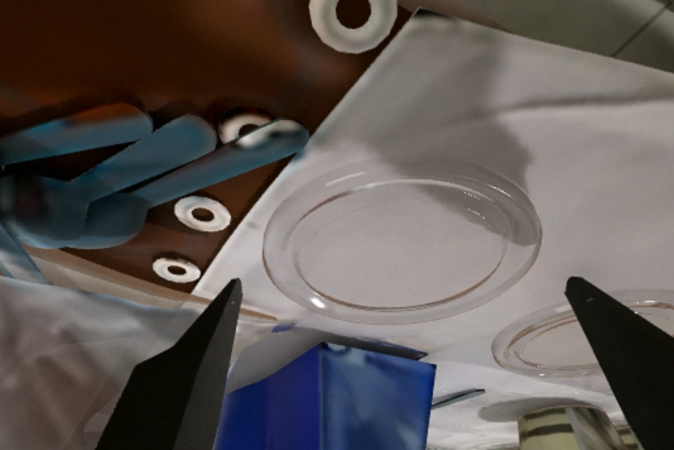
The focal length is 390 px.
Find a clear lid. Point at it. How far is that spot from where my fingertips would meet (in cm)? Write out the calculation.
Where the fingertips would meet: at (403, 266), depth: about 11.7 cm
Clear lid: at (372, 258), depth: about 11.7 cm
Ahead = object depth - fingertip depth = 11.7 - 11.7 = 0.0 cm
Right of the fingertips: about -0.9 cm
Down from the fingertips: about -0.2 cm
Straight-line distance = sqrt(ahead^2 + right^2 + down^2) = sqrt(0.0^2 + (-0.9)^2 + (-0.2)^2) = 0.9 cm
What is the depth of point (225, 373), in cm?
9.2
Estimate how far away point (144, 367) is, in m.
0.075
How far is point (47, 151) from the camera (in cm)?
8.6
